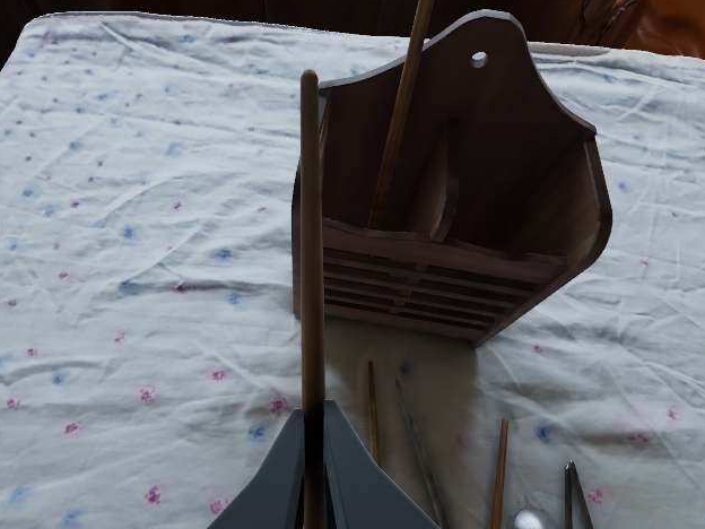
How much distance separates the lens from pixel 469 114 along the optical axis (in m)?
0.207

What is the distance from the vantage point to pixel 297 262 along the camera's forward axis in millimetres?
223

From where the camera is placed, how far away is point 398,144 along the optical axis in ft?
0.677

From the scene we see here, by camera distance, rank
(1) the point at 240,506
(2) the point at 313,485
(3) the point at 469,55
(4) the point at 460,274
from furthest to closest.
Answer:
(4) the point at 460,274
(3) the point at 469,55
(2) the point at 313,485
(1) the point at 240,506

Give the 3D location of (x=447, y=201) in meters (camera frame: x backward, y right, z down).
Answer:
(-0.184, 0.043, -0.028)

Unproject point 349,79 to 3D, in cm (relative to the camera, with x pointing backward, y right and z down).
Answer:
(-20.1, -0.2, -9.1)

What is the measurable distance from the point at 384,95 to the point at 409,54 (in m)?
0.026

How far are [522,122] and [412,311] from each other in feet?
0.413

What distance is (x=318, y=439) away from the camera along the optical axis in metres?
0.100

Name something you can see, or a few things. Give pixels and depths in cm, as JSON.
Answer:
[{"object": "gray metal chopstick", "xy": [436, 504], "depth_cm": 23.4}, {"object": "wooden chopstick", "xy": [374, 450], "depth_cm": 24.7}]

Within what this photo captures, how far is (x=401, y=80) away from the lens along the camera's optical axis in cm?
18.7

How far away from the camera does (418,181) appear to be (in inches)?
9.91

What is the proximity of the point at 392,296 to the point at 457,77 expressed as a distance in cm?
12.5

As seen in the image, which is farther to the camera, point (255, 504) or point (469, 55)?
point (469, 55)

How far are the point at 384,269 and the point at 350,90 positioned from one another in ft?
0.308

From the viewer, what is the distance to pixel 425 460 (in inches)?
9.72

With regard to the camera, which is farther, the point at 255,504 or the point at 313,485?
the point at 313,485

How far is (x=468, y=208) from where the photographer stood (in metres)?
0.268
